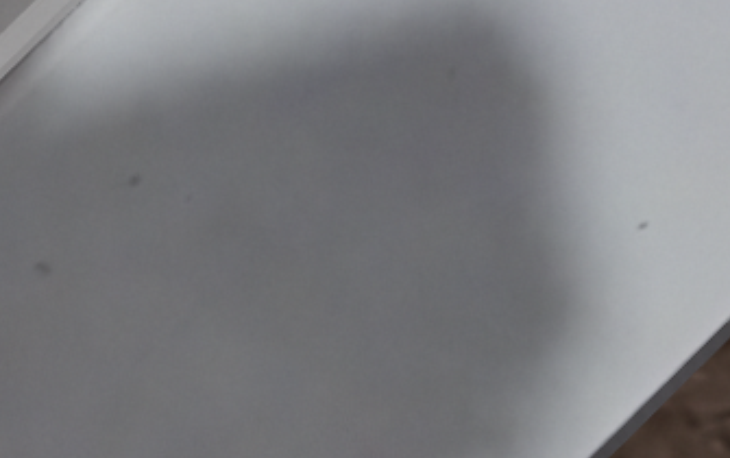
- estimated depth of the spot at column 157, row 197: 1.36 m
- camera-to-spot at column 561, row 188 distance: 1.37 m
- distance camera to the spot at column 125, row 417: 1.33 m
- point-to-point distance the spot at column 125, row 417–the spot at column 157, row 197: 0.07 m
